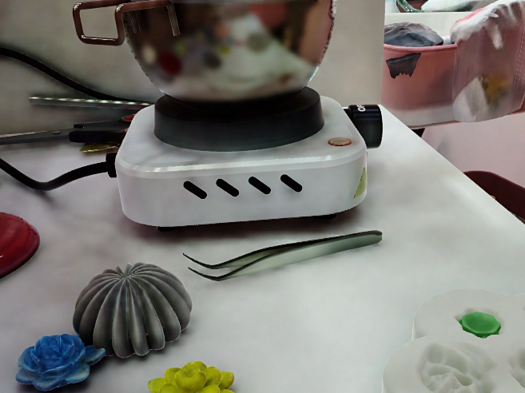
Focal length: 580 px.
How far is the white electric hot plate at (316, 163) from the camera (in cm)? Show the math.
Physical size ≈ 16.0 cm
Edge pixels: (106, 167), (366, 150)
Apparent size = sqrt((366 - 106)^2 + (167 - 150)^2) = 261 px
Depth = focal length * physical size / apparent size = 580 * 16.0 / 261 = 35.6 cm
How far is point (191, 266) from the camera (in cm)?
33.1
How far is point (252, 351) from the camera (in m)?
0.264
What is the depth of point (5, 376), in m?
0.253
